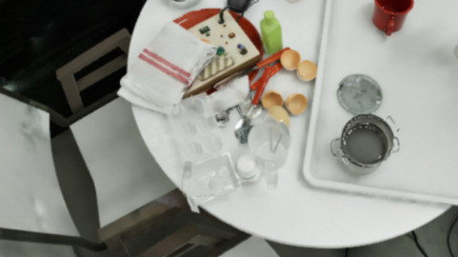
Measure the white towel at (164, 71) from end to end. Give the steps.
Real size ≈ 19.4 cm
Opposite edges: (139, 106), (192, 34)
Size in pixels = √((192 − 139)² + (106 − 34)²) = 89 px
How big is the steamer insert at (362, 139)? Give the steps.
Real size ≈ 9.9 cm
Opposite edges: (341, 138), (394, 141)
Size in pixels = √((394 − 341)² + (141 − 138)²) = 53 px
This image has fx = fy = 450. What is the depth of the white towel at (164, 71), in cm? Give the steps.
Distance from the camera = focal length × real size / size in pixels = 450 × 19.4 / 89 = 98.1 cm
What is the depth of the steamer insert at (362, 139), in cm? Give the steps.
Distance from the camera = focal length × real size / size in pixels = 450 × 9.9 / 53 = 84.1 cm
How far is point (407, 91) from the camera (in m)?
0.922
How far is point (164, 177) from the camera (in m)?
1.267
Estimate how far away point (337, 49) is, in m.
0.967
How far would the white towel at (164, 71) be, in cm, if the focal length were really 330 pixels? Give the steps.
Distance from the camera = focal length × real size / size in pixels = 330 × 19.4 / 89 = 71.9 cm
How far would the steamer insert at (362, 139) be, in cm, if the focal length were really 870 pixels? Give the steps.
Distance from the camera = focal length × real size / size in pixels = 870 × 9.9 / 53 = 162.5 cm
